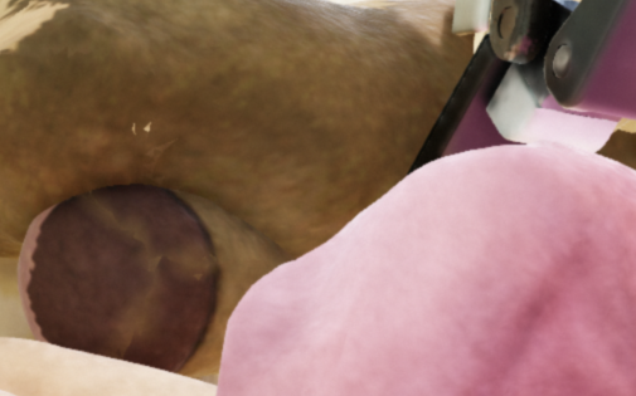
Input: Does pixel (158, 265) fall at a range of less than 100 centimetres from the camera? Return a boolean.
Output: True
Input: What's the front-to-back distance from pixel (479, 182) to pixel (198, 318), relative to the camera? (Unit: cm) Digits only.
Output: 12.3
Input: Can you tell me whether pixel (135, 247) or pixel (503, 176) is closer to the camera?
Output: pixel (503, 176)
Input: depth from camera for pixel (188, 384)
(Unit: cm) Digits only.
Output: 47.2
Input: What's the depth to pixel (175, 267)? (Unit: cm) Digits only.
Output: 49.1
